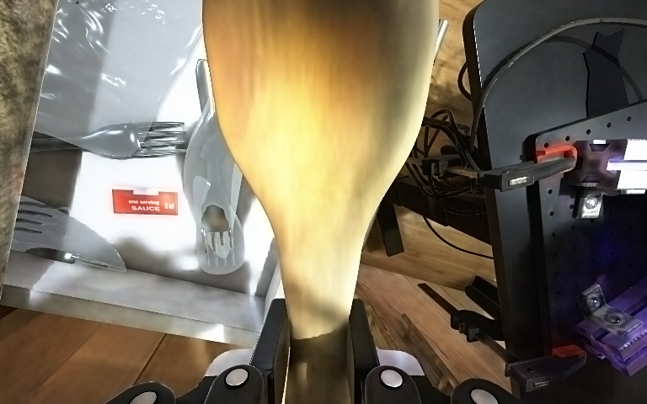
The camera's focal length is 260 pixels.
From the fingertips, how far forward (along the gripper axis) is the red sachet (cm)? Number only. 12.8
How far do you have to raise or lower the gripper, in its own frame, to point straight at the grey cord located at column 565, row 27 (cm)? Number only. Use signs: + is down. -18.8
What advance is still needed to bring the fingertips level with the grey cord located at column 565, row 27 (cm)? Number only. 15.5
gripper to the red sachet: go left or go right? left
